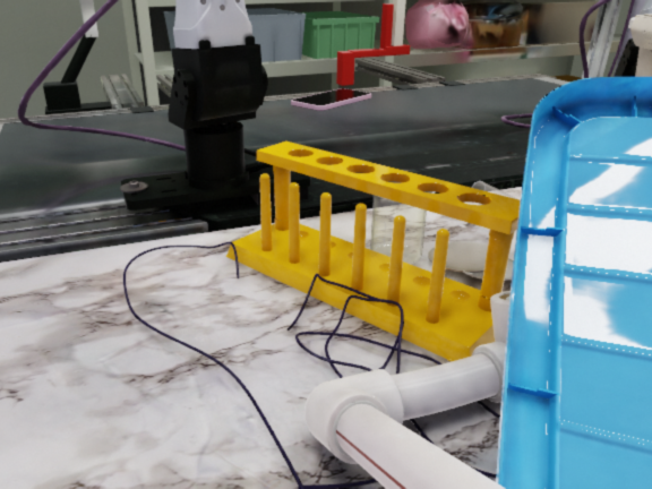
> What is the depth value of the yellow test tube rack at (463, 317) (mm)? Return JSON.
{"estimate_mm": 394}
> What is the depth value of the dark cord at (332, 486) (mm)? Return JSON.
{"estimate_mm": 278}
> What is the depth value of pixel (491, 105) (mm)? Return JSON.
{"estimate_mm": 1063}
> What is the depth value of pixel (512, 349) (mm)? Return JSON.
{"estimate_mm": 280}
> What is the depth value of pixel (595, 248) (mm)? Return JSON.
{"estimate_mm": 302}
